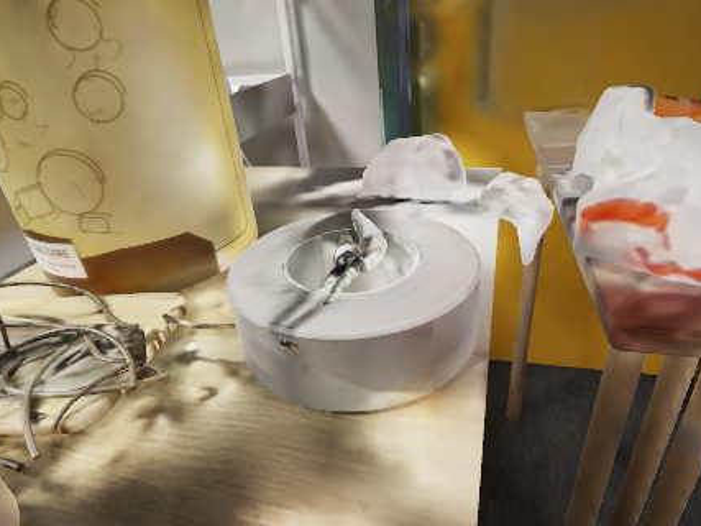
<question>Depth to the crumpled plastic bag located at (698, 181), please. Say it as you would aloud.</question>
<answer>three hundred fifty-six millimetres</answer>
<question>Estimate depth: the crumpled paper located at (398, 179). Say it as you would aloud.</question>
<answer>four hundred thirty-two millimetres</answer>
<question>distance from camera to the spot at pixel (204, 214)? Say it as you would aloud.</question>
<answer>three hundred thirty-three millimetres</answer>
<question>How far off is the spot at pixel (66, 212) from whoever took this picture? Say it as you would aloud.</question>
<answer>two hundred ninety-five millimetres</answer>
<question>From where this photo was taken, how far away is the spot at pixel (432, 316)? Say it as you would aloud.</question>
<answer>two hundred three millimetres</answer>
